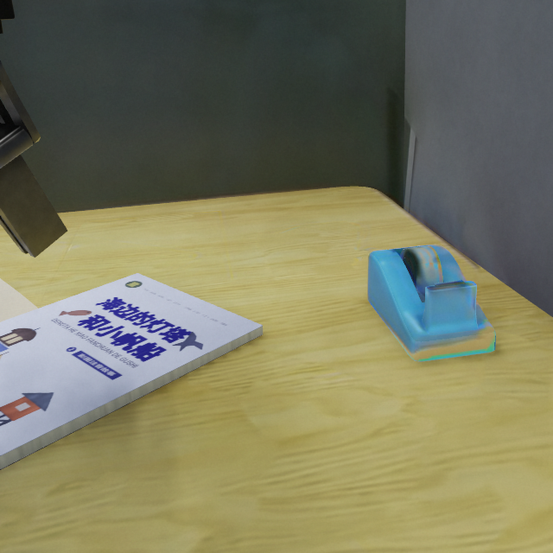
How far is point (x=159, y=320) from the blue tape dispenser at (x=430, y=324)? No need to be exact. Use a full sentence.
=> The estimated distance from the blue tape dispenser at (x=430, y=324) to point (x=159, y=320) is 0.18 m.
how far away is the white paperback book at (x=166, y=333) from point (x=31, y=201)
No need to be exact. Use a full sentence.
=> A straight line from point (x=31, y=201) to the white paperback book at (x=166, y=333) would be 0.14 m long.
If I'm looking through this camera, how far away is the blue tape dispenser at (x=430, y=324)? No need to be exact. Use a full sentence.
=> The picture puts the blue tape dispenser at (x=430, y=324) at a depth of 0.40 m.
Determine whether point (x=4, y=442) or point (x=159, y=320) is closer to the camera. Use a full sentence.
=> Point (x=4, y=442) and point (x=159, y=320) differ in depth, and the closer of them is point (x=4, y=442).
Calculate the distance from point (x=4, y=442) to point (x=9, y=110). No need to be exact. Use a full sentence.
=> The distance from point (x=4, y=442) to point (x=9, y=110) is 0.17 m.
